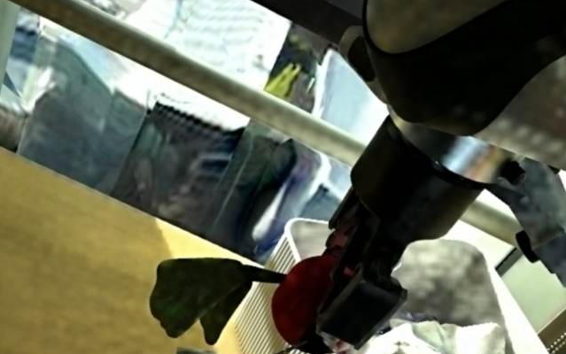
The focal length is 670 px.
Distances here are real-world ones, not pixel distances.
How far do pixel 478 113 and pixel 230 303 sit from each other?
32.9 cm

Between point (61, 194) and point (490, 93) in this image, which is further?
point (61, 194)

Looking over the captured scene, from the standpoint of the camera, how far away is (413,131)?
0.378 meters

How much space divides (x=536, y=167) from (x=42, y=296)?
19.80 inches

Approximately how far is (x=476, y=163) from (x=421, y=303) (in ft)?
1.791

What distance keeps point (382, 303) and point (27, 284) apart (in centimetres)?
43.9

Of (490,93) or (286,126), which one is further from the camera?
(286,126)

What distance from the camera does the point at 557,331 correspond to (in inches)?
36.63

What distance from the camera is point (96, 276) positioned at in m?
0.738

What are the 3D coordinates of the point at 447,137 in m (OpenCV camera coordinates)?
(0.090, -0.021, 0.368)

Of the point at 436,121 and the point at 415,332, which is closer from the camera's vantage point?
the point at 436,121

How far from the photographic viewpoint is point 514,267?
3.537ft

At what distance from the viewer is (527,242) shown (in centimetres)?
40.0

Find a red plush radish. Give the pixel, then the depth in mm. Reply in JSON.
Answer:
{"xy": [213, 283], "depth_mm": 502}

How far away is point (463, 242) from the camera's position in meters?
0.828

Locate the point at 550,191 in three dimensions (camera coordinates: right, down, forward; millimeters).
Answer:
(162, 9, 407)

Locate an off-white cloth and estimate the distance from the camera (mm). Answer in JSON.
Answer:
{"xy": [486, 340], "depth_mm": 711}

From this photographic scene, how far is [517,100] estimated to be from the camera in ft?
0.765

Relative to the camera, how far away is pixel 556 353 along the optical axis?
953mm
